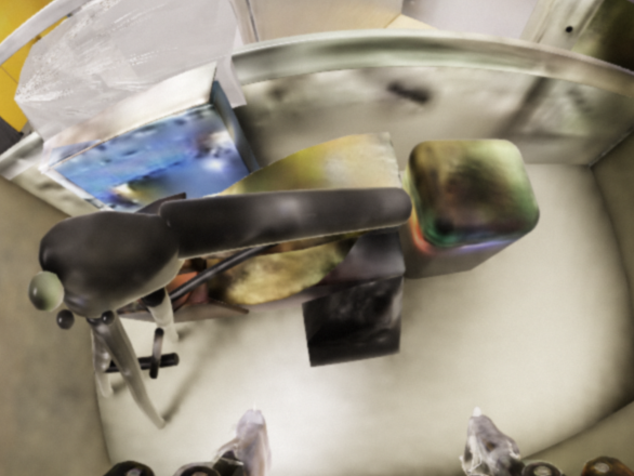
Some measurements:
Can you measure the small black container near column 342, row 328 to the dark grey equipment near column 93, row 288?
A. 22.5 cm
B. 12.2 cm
B
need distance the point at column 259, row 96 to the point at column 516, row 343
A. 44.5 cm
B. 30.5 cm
B
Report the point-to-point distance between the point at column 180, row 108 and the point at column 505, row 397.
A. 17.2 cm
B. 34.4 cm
B
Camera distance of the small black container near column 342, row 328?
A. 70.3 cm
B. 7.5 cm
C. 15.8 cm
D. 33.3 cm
C
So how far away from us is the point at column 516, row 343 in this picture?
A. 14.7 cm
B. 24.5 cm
B
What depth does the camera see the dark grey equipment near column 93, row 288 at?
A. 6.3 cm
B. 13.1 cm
A
